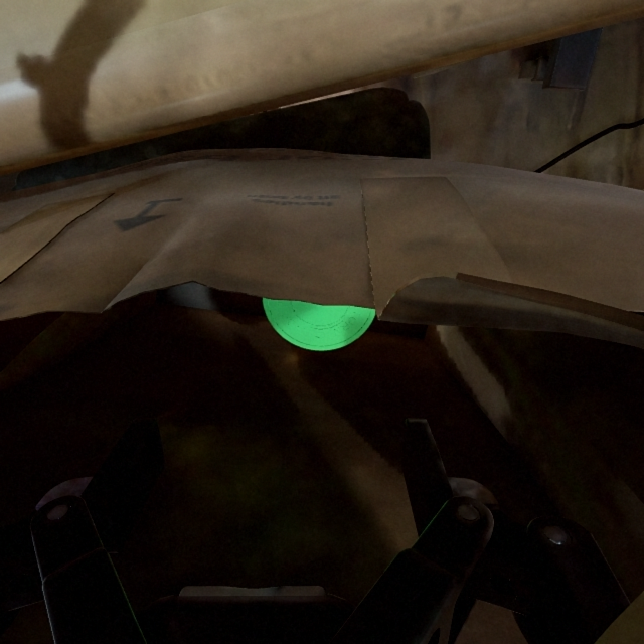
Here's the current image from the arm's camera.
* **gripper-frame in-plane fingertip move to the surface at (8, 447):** Left 12.8 cm; down 2.9 cm
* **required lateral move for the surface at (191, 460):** Left
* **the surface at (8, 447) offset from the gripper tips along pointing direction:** 2.0 cm
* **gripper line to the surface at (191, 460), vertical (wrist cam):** Down 5.5 cm
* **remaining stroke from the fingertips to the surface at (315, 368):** 17.6 cm
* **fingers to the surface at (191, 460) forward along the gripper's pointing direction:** 4.2 cm
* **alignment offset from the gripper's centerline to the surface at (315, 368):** Right 0.9 cm; down 7.2 cm
